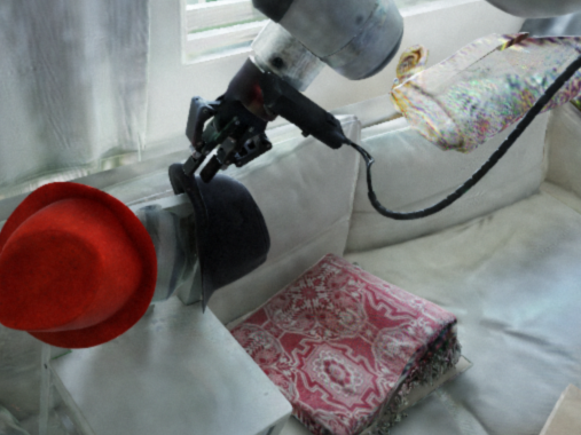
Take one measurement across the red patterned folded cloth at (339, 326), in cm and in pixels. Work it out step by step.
True span ~ 36.5 cm
Opposite edges: (298, 278), (406, 403)
Span in the image = sqrt((406 - 298)**2 + (403 - 278)**2) = 165 px
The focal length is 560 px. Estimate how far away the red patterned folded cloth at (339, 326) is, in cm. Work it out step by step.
Depth = focal length * true span / span in the image = 560 * 36.5 / 165 = 123.9 cm
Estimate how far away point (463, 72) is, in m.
1.414
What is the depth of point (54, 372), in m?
0.814
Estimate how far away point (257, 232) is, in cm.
85.2
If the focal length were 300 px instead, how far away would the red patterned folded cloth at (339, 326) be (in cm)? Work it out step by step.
Depth = focal length * true span / span in the image = 300 * 36.5 / 165 = 66.4 cm
